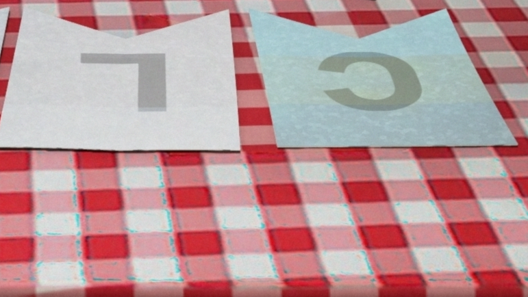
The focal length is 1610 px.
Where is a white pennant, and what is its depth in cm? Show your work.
Position in the image: (151, 98)
Endpoints: (9, 77), (235, 80)
Apparent span = √((235 − 9)² + (80 − 77)²) = 226 px
Real span ≈ 11.5 cm
Distance = focal length × real span / apparent span = 1610 × 11.5 / 226 = 81.9 cm
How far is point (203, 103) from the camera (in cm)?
80.0
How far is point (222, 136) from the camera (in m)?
0.771
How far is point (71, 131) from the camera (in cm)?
77.2
